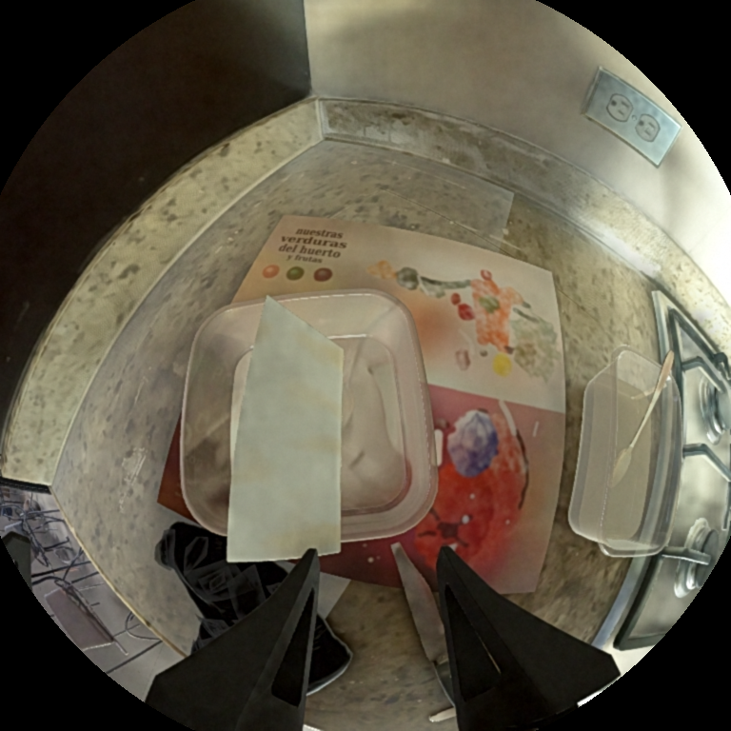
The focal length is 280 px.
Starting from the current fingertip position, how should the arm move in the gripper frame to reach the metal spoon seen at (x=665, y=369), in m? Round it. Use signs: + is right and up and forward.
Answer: [+0.25, +0.06, +0.06]
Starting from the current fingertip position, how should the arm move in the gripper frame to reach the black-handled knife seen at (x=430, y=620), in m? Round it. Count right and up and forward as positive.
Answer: [+0.04, -0.10, +0.01]
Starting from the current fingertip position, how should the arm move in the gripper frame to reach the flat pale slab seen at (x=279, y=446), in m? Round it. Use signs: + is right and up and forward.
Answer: [-0.05, +0.03, +0.04]
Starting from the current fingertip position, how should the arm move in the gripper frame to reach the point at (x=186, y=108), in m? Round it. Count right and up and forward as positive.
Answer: [-0.19, +0.31, +0.15]
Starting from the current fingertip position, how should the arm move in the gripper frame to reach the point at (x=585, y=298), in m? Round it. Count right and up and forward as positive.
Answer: [+0.23, +0.11, +0.17]
